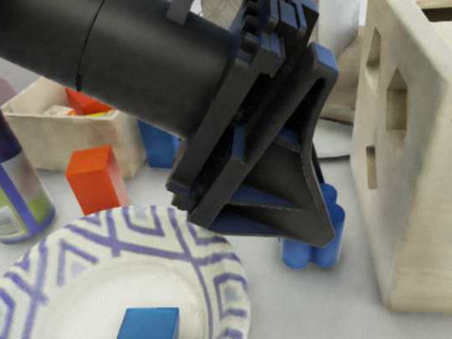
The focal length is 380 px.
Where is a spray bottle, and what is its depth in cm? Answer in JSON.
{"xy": [13, 199], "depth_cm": 27.5}
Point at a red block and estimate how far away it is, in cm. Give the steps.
Position in the image: (99, 179)
Endpoints: (71, 188), (120, 171)
Apparent span = sqrt((120 - 71)^2 + (188 - 171)^2) = 52 px
True span: about 3.9 cm
Distance from the camera = focal length * true span / apparent span = 380 * 3.9 / 52 = 28.5 cm
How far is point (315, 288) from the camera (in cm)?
23.2
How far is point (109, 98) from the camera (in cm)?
17.2
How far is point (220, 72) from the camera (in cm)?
16.3
